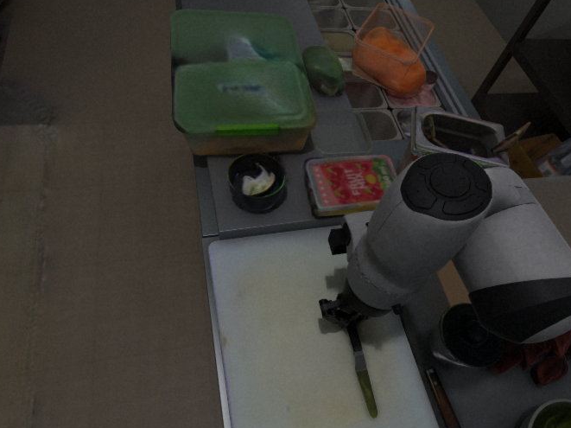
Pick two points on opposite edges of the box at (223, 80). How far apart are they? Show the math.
Actual size ≈ 25.9 cm
Edge pixels: (171, 82), (307, 78)
Apparent size = sqrt((307 - 171)^2 + (82 - 78)^2) = 136 px
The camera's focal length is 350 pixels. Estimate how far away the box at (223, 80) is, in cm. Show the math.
Distance from the camera = focal length * actual size / apparent size = 350 * 25.9 / 136 = 66.7 cm
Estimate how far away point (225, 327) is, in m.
0.556
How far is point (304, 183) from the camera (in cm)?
67.7
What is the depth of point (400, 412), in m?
0.538
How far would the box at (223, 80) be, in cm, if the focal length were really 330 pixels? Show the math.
Distance from the camera = focal length * actual size / apparent size = 330 * 25.9 / 136 = 62.8 cm
